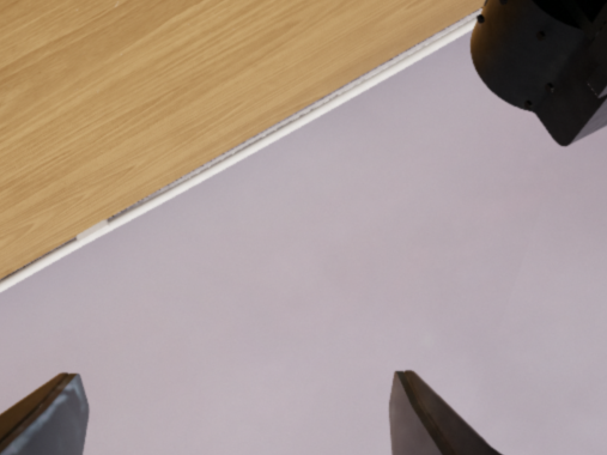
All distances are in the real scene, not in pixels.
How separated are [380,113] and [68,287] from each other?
0.31 meters

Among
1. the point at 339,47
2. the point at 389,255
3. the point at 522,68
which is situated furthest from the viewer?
the point at 389,255

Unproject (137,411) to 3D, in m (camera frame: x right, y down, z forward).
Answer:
(-0.139, 0.154, 0.749)

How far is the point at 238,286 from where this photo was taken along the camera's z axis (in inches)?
30.28

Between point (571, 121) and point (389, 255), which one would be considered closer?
point (571, 121)

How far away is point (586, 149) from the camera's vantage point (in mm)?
770

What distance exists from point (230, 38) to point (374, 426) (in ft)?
1.07

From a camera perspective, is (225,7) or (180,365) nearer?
(225,7)

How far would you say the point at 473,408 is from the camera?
2.366 feet

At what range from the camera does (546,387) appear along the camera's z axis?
720mm

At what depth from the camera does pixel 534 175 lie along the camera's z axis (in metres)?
0.77

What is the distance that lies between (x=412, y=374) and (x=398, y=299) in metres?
0.62

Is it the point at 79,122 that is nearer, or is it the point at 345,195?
the point at 79,122

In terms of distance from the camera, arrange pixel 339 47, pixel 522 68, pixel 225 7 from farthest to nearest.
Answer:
pixel 339 47 → pixel 225 7 → pixel 522 68

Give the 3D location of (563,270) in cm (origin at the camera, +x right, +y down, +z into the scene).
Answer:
(21.3, 3.5, 74.4)

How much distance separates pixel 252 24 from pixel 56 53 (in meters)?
0.14

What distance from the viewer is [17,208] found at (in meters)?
0.67

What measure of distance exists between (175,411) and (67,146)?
24.6 cm

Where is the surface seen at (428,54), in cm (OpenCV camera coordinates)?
(10.9, -15.1, 79.4)

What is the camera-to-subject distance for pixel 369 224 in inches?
30.39

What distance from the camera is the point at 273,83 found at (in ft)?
2.33

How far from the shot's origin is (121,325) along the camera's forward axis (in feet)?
2.53

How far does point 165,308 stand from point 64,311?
91 mm
